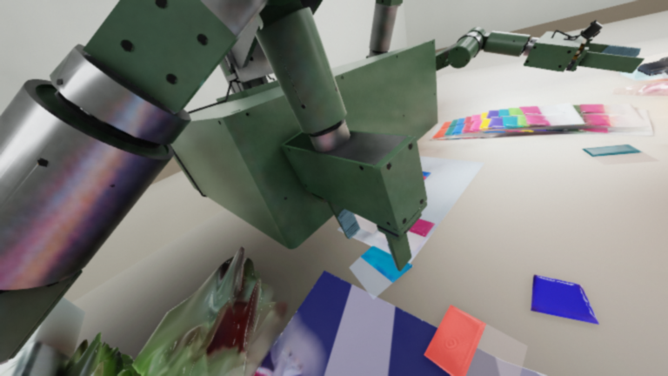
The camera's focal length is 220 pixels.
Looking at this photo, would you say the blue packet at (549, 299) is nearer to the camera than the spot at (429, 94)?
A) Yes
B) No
A)
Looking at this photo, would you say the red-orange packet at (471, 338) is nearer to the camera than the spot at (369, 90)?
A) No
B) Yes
B)
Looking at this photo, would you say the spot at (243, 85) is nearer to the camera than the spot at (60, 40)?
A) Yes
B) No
A)
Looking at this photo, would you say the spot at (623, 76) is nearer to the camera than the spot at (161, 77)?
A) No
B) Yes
A)
